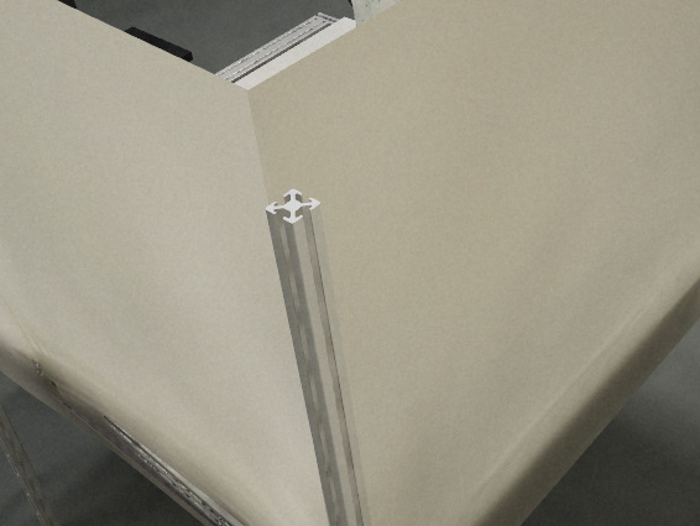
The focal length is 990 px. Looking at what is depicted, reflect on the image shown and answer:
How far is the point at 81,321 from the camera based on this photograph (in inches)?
58.84

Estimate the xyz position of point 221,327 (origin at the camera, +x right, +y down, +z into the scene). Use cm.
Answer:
(-13.7, 6.8, 108.7)

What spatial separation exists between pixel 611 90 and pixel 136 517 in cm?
170.9

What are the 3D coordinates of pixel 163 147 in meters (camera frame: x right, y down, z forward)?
(-0.172, -0.107, 0.926)

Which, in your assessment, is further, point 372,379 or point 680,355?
point 680,355

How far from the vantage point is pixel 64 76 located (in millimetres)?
995

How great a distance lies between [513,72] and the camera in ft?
3.335

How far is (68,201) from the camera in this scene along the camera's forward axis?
121.0 cm

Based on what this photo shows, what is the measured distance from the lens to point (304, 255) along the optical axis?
2.456 feet

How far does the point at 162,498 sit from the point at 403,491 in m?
1.384

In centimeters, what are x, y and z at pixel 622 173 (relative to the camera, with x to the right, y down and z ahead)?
(37.4, -12.1, 132.8)

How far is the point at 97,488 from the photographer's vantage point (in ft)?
8.308

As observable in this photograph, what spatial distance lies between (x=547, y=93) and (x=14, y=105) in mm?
606

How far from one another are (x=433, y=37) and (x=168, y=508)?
183.0cm

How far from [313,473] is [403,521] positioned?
21.7 centimetres

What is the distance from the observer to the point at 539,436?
1.496 metres

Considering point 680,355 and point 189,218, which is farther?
point 680,355

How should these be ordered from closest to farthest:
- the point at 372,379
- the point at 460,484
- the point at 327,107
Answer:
1. the point at 327,107
2. the point at 372,379
3. the point at 460,484

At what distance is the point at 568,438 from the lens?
1.593m

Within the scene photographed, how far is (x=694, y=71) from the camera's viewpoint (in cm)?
136.7

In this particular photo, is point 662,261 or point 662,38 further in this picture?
point 662,261

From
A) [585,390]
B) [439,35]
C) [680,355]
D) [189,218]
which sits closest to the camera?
[439,35]

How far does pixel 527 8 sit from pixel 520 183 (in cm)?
22.2
